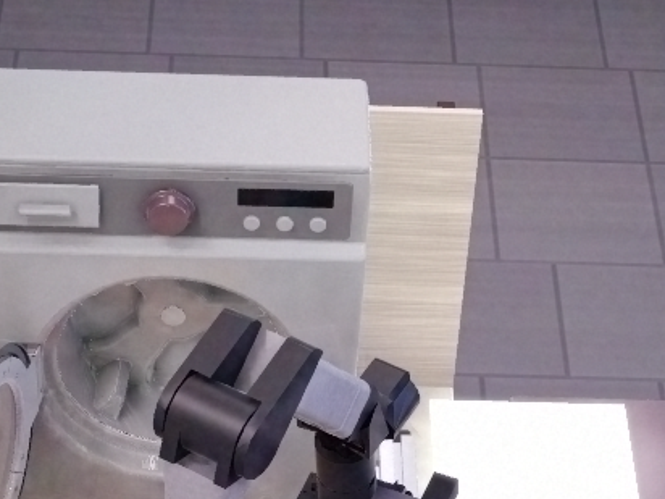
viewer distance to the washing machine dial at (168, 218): 2.20 metres
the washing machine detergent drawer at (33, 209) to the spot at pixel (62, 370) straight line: 0.25 metres
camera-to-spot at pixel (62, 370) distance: 2.38 metres
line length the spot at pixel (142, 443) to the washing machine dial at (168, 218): 0.33 metres
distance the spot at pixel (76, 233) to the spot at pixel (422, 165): 0.54 metres
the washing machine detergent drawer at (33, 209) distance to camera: 2.19 metres
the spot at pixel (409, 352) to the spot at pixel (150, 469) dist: 0.50 metres
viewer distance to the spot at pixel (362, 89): 2.28 metres
